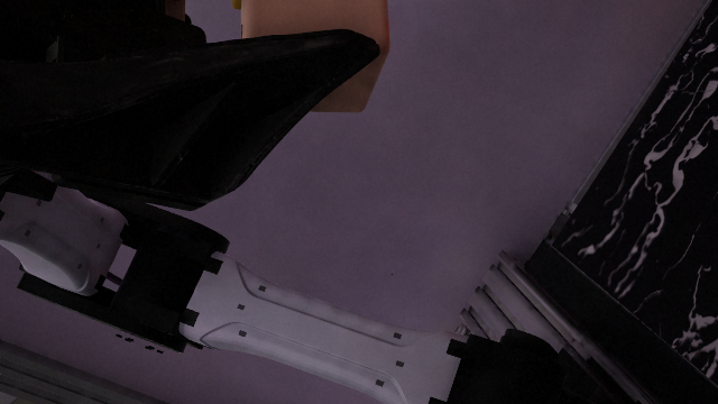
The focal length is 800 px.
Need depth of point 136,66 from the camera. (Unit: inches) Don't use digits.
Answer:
eight inches
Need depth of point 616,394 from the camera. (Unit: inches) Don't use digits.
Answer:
twenty-five inches
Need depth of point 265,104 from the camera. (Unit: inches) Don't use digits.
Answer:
nine inches
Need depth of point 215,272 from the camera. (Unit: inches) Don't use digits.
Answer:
twenty-three inches
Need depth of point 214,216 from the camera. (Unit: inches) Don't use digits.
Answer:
thirty-one inches
